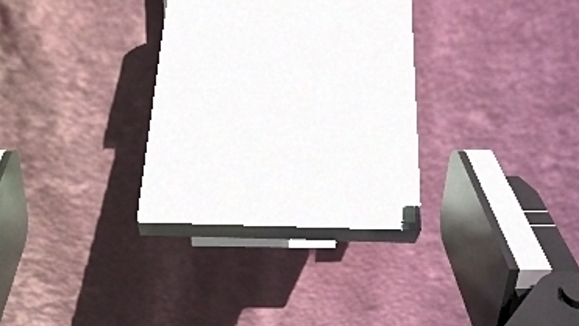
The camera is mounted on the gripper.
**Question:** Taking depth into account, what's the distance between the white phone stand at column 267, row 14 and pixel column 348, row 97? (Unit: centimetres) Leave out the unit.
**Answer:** 3.1

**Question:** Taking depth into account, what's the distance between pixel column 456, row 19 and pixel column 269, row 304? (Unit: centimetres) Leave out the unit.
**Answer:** 13.0

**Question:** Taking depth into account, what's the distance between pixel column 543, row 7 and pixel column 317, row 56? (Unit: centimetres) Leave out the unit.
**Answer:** 8.7

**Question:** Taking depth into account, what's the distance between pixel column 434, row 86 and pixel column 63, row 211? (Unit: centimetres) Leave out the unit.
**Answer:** 13.4

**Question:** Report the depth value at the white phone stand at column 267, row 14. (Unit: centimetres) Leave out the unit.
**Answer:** 20.6

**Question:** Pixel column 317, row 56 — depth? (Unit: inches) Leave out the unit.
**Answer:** 7.9

